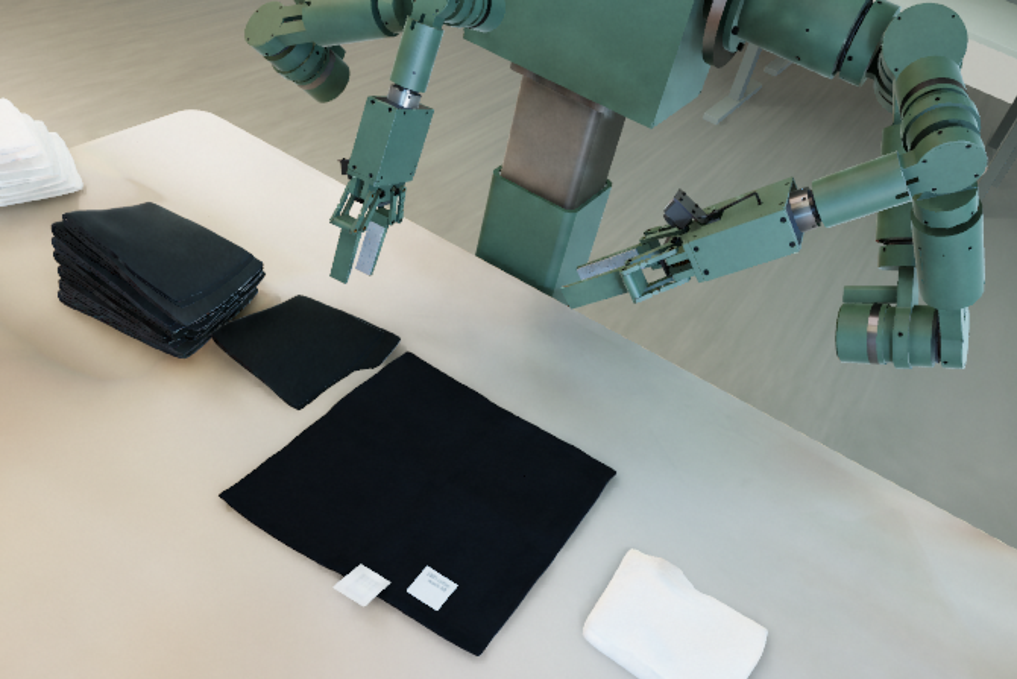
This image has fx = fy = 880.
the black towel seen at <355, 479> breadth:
12.3 in
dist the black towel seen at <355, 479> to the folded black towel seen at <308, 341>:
8.6 in
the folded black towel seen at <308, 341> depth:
42.6 in
